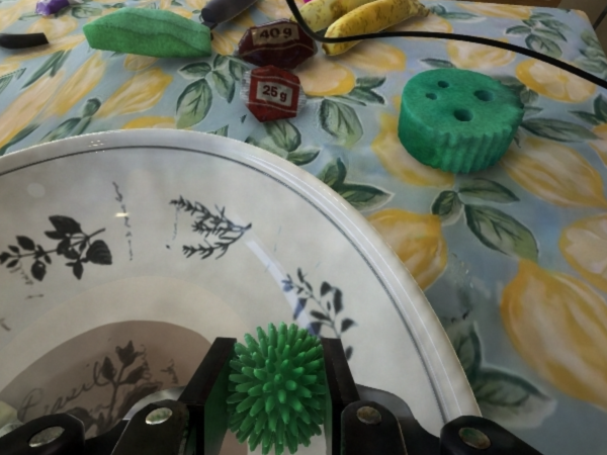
Operator: Compared to the green spiky ball at pixel x=280, y=376, how much farther from the lens is the green ribbed cylinder at pixel x=459, y=118?
[A] 32.6 centimeters [B] 64.6 centimeters [C] 16.4 centimeters [D] 128.3 centimeters
Robot: [C]
Operator: camera to the small red wrapped packet at pixel x=282, y=95 distance pls
[A] 28.8 centimeters [B] 15.0 centimeters
Robot: [A]
Operator: In terms of depth, which comes first from the camera: the spot at x=556, y=241 or the black curved bar at pixel x=25, y=43?
[A] the black curved bar at pixel x=25, y=43 [B] the spot at x=556, y=241
Robot: [B]
Operator: Does the spot at x=444, y=195 appear closer to the camera than the spot at x=253, y=103 in this picture?
[A] No [B] Yes
Robot: [B]
Operator: What's the depth to the spot at x=381, y=218?
[A] 106.5 centimeters [B] 49.7 centimeters [C] 23.2 centimeters
Robot: [C]
Operator: What's the z-distance of the spot at x=338, y=100 from the camera?
[A] 31.1 centimeters [B] 67.4 centimeters
Robot: [A]
